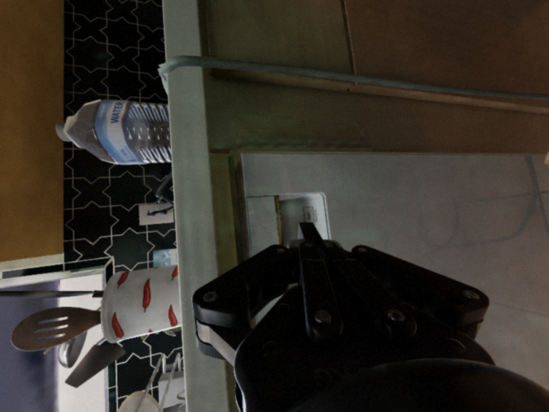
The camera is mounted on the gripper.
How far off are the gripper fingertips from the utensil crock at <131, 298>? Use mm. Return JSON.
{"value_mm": 404}

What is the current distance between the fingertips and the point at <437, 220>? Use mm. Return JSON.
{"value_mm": 271}

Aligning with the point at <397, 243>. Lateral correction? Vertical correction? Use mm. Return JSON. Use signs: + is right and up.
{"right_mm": 154, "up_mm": -66}

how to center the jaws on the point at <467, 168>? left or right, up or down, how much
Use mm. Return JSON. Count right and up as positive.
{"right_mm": 316, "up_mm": 28}

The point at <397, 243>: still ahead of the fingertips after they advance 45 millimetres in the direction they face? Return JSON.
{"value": true}

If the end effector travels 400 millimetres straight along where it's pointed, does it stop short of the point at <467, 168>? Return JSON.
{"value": false}

